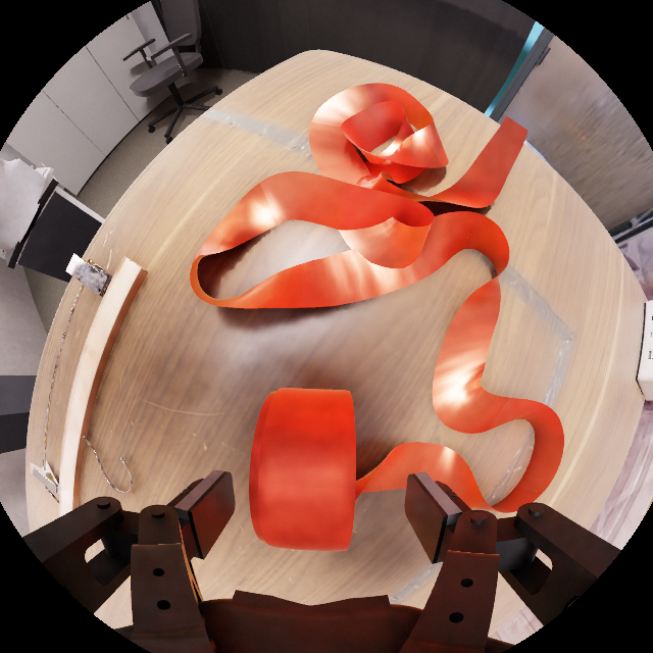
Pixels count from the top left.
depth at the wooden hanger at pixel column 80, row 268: 148 millimetres.
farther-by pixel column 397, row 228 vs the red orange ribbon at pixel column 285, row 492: 75 millimetres.
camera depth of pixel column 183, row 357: 166 millimetres.
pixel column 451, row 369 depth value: 162 millimetres.
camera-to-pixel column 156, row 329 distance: 169 millimetres.
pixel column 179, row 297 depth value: 172 millimetres.
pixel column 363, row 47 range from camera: 803 millimetres.
